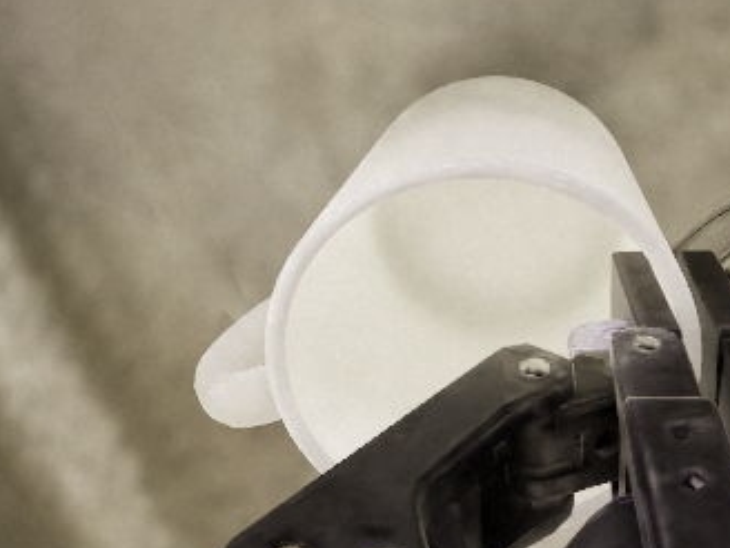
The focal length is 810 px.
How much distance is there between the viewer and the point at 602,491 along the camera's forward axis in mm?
153

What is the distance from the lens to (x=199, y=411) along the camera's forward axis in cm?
29.9

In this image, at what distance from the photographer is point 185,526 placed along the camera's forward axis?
0.320 metres

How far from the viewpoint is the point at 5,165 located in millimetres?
272

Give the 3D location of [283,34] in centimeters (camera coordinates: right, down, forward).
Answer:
(-2.2, -6.9, 24.1)

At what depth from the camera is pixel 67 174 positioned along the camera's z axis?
27.0 centimetres

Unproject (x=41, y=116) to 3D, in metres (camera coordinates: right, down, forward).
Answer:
(-0.094, -0.047, 0.264)

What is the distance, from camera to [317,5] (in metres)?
0.235

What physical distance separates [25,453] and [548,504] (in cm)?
22.0

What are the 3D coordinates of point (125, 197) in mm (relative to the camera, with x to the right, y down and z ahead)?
(-72, -24, 271)

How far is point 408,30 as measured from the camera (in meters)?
0.232

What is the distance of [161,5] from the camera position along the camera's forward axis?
24.4cm

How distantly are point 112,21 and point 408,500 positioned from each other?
199mm

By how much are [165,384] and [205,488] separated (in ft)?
0.146

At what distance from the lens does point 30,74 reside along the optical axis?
0.259 metres
